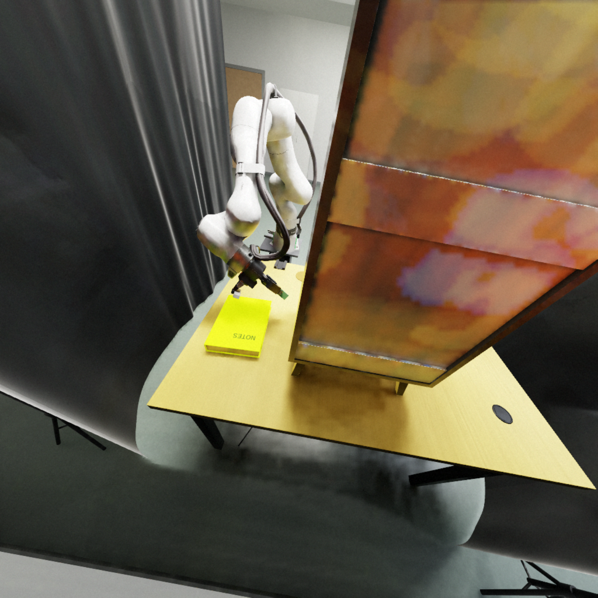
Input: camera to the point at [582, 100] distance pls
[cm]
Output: 17.7
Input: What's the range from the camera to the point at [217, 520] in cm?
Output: 86.1
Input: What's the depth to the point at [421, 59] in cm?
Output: 17.2
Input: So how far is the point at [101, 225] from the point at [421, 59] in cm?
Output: 114.6
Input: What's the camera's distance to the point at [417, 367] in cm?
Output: 47.3
